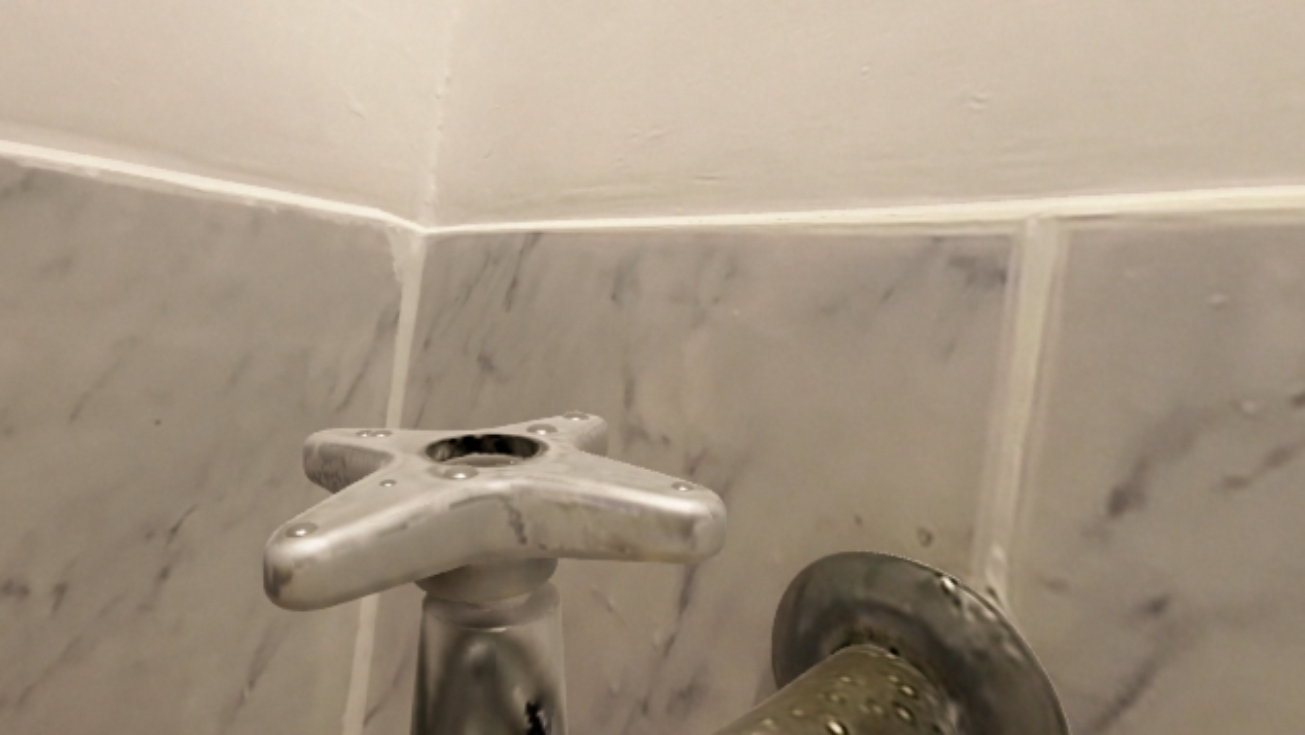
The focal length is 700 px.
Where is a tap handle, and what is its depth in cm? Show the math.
Pixel: (480, 493)
Edge pixels: (284, 524), (715, 494)
Apparent size = √((715 − 284)² + (524 − 494)²) = 432 px
Physical size ≈ 3.7 cm
Depth = focal length × physical size ÷ apparent size = 700 × 3.7 ÷ 432 = 6.0 cm
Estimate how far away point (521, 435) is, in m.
0.082
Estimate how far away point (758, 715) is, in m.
0.116
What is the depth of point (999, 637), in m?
0.124
